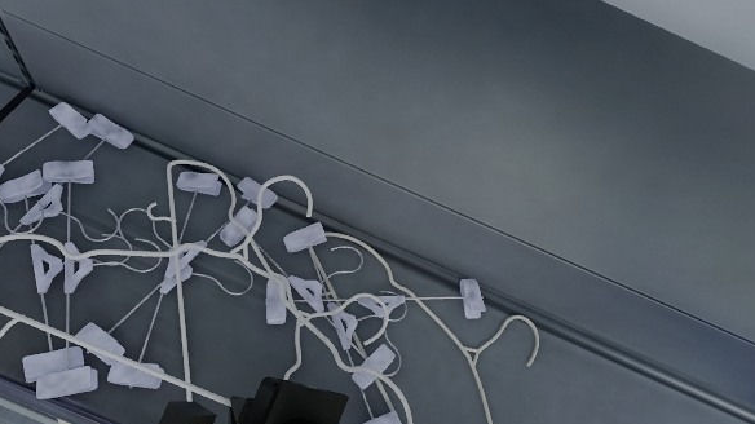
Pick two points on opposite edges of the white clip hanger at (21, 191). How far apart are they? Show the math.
True size ≈ 4.8 cm
Opposite edges: (10, 202), (40, 173)
Size in the image = √((40 - 10)² + (202 - 173)²) = 42 px
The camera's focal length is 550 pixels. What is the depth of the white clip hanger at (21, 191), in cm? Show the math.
Distance from the camera = focal length · true size / size in the image = 550 · 4.8 / 42 = 62.9 cm
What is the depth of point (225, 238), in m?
0.662
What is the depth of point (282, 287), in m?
0.526
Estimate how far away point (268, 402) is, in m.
0.404
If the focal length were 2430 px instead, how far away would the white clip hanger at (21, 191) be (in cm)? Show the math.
Distance from the camera = focal length · true size / size in the image = 2430 · 4.8 / 42 = 277.7 cm
